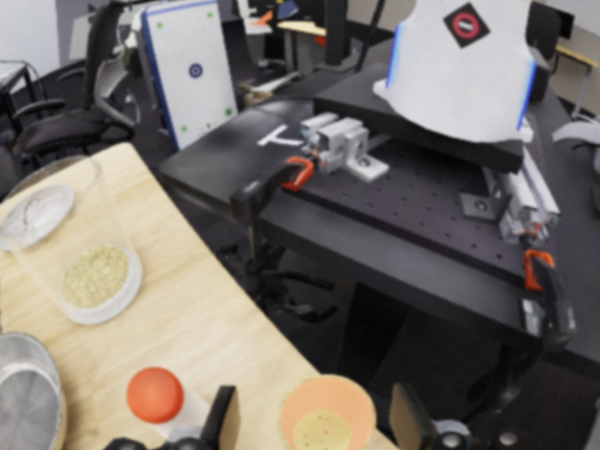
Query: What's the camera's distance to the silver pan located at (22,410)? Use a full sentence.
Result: From the look of it, the silver pan located at (22,410) is 0.139 meters from the camera.
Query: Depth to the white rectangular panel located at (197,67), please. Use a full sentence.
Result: The range from the camera to the white rectangular panel located at (197,67) is 1.696 meters.
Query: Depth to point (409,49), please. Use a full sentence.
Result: Point (409,49) appears at a camera distance of 0.262 meters.
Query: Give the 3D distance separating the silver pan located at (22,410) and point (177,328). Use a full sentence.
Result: distance from the silver pan located at (22,410) to point (177,328) is roughly 0.143 meters
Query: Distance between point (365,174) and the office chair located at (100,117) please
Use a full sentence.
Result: Point (365,174) and the office chair located at (100,117) are 1.404 meters apart.
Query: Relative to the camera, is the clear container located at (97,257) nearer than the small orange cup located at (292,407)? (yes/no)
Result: No.
